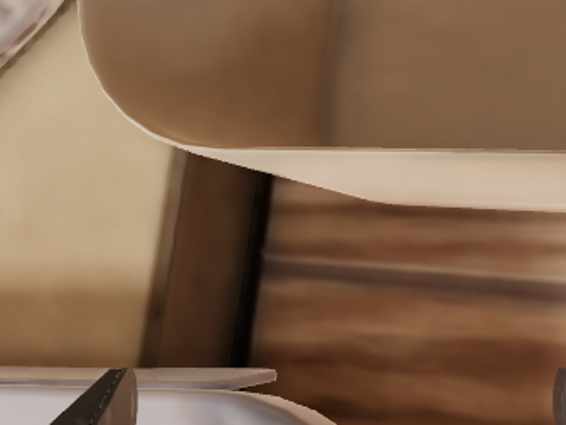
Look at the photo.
<question>does the point at column 339, row 49 exceed 0.65 metres in distance from the camera
Yes or no?</question>
<answer>No</answer>
<question>Which would the camera see as farther away: the point at column 516, row 349 or the point at column 174, row 407?</question>
<answer>point at column 516, row 349</answer>
<question>Estimate depth: the point at column 199, row 371. Measure in m.</question>
<answer>0.214</answer>
<question>Need depth of the point at column 113, row 176 from the camera. Measure in m.</question>
<answer>0.247</answer>
<question>Give the depth of the point at column 275, row 27 relative to the camera. Measure in m.</question>
<answer>0.246</answer>
